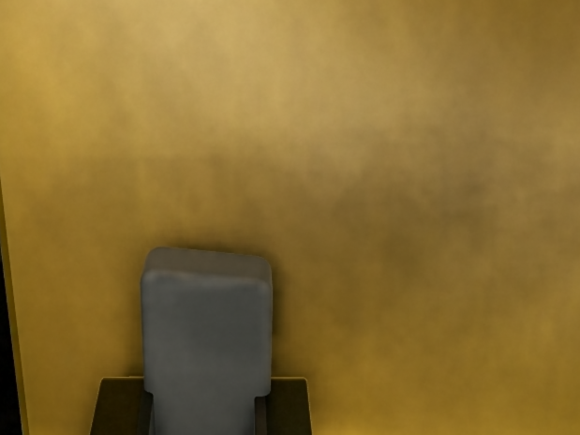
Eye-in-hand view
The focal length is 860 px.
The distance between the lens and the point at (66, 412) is 4.7 inches.
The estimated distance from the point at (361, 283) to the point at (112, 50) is 1.7 inches.
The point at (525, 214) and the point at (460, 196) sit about 0.3 inches from each other.
